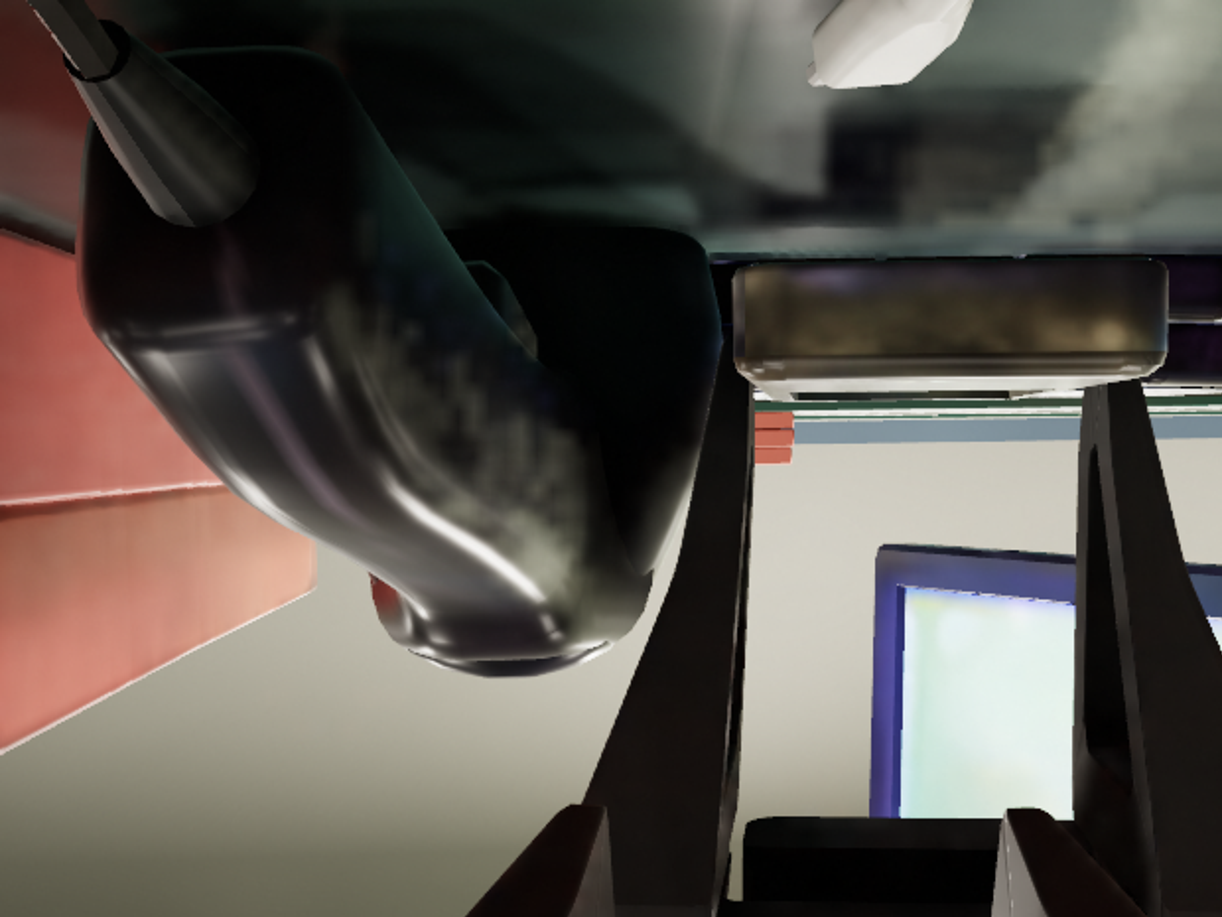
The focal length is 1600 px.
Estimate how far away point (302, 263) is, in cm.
13.6
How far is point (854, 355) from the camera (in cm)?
17.1
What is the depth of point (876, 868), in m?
0.237
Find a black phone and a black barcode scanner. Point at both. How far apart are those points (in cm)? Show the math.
Black phone: at (822, 324), depth: about 17.1 cm
Black barcode scanner: at (468, 523), depth: about 19.0 cm
Offset across the image: about 4.6 cm
Depth offset = 19.0 - 17.1 = 1.9 cm
Total distance = sqrt(offset across the image^2 + depth offset^2) = sqrt(4.6^2 + 1.9^2) = 5.0 cm
